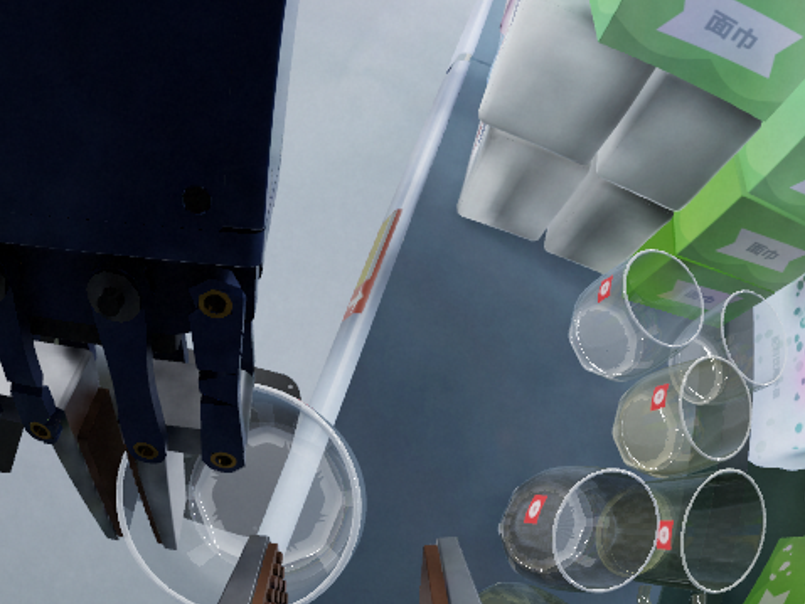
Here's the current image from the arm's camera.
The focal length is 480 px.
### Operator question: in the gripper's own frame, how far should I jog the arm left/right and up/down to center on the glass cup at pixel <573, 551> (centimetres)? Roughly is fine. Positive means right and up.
[+15, -16]

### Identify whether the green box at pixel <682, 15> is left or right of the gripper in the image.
right

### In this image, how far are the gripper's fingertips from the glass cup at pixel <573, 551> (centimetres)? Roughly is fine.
28

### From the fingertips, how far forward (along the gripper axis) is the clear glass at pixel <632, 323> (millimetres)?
190

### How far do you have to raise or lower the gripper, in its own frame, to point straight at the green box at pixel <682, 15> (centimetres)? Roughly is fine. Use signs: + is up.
+17

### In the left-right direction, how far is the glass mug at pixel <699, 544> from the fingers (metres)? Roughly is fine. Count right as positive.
+0.25

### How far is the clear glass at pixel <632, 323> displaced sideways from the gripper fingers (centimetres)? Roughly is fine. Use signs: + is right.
+18

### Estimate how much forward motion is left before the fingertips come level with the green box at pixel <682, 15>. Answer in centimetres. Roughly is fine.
11

